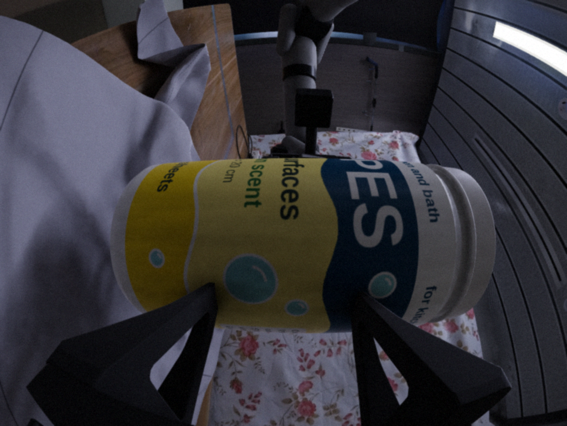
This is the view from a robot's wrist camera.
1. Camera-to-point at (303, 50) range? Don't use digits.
Fifteen inches.
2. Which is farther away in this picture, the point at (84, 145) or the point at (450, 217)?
The point at (84, 145).
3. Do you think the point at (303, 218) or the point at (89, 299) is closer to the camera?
The point at (303, 218).
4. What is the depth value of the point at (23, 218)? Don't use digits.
Four inches.
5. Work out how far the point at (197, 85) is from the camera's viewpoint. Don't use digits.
Fifteen inches.
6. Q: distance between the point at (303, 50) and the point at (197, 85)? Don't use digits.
Eight inches.
